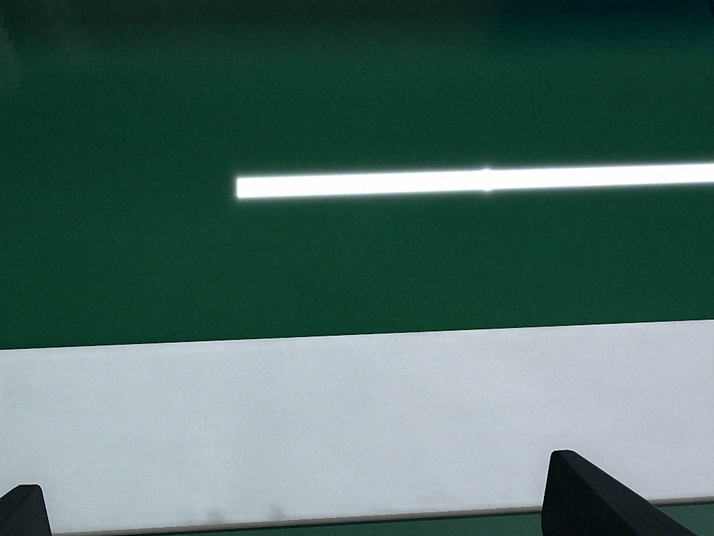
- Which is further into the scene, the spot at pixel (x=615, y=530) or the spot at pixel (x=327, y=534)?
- the spot at pixel (x=327, y=534)
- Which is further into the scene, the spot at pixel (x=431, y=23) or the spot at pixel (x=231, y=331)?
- the spot at pixel (x=431, y=23)
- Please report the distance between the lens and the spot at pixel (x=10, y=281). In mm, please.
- 191 mm
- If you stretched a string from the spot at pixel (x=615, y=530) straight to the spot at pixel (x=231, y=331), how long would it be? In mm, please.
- 113 mm
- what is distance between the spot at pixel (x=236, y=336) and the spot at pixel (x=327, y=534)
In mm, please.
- 50 mm
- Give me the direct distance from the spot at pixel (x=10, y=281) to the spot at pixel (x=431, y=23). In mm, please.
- 133 mm
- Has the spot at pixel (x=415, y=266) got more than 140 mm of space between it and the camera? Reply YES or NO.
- YES
